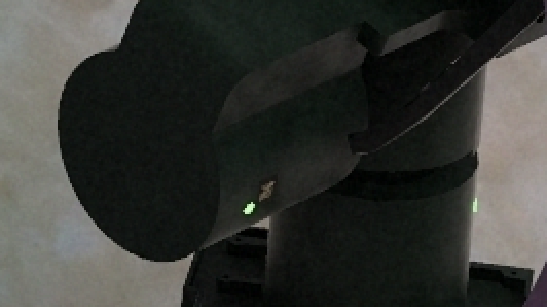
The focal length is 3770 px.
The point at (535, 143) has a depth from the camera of 1.25m.
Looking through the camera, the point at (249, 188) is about 0.95m away.
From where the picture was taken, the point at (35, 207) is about 1.24m away.
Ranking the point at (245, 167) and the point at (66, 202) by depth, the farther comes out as the point at (66, 202).
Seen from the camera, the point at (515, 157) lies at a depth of 1.25m.
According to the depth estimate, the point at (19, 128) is 1.26m from the camera.
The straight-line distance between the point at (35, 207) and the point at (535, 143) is 0.17m.
